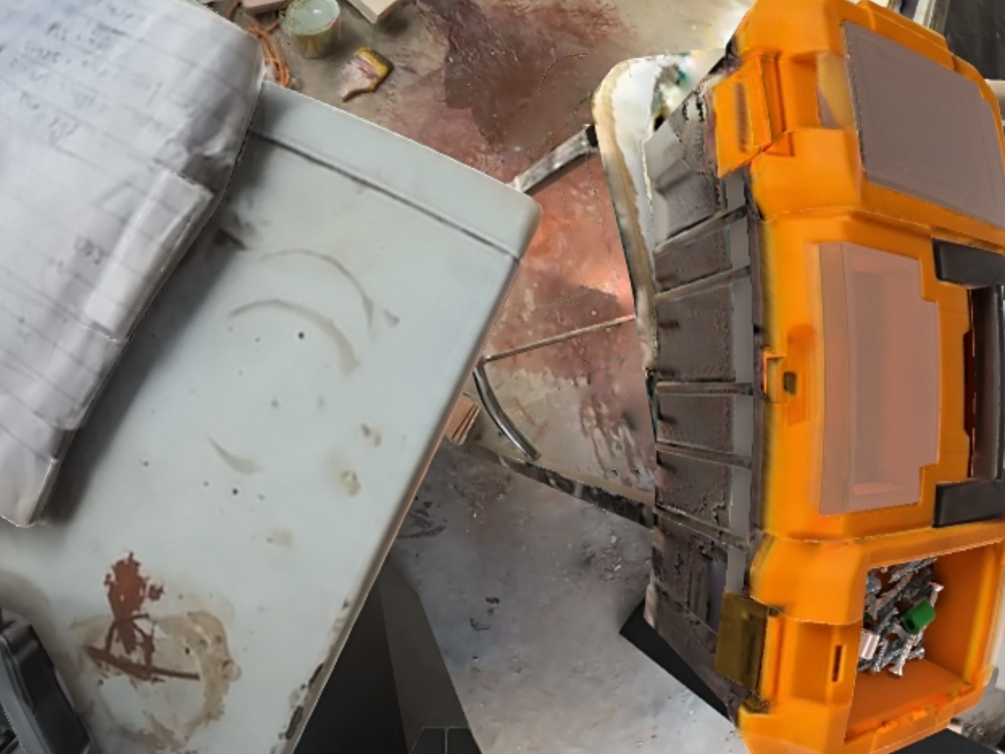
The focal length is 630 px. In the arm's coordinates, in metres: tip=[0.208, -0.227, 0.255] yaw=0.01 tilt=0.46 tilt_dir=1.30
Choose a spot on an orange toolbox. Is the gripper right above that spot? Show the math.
Orange toolbox: pixel (809, 281)
Where the gripper would land: (388, 548)
Error right in the image: about 0.188 m
Error up in the image: about 0.121 m
Image right, in the arm's axes = (cos(yaw), sin(yaw)) = (cos(0.01), sin(0.01)) = (1.000, 0.010)
Image up, in the arm's axes = (-sin(yaw), cos(yaw)) = (-0.010, 1.000)
Move = error right * image right + error up * image up = 0.188 * (1.000, 0.010) + 0.121 * (-0.010, 1.000) = (0.187, 0.123) m
Target = tip + move = (0.208, -0.227) + (0.187, 0.123) = (0.395, -0.104) m
Distance to move = sqrt(0.187^2 + 0.123^2) = 0.224 m
Lined up (within 0.02 m)? 0.224 >= 0.02, so no
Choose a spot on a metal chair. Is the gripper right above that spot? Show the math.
Metal chair: pixel (620, 133)
Where the gripper would land: (388, 548)
Error right in the image: about 0.173 m
Error up in the image: about 0.265 m
Image right, in the arm's axes = (cos(yaw), sin(yaw)) = (cos(0.01), sin(0.01)) = (1.000, 0.010)
Image up, in the arm's axes = (-sin(yaw), cos(yaw)) = (-0.010, 1.000)
Move = error right * image right + error up * image up = 0.173 * (1.000, 0.010) + 0.265 * (-0.010, 1.000) = (0.170, 0.267) m
Target = tip + move = (0.208, -0.227) + (0.170, 0.267) = (0.378, 0.040) m
Distance to move = sqrt(0.170^2 + 0.267^2) = 0.317 m
Lined up (within 0.02 m)? 0.317 >= 0.02, so no
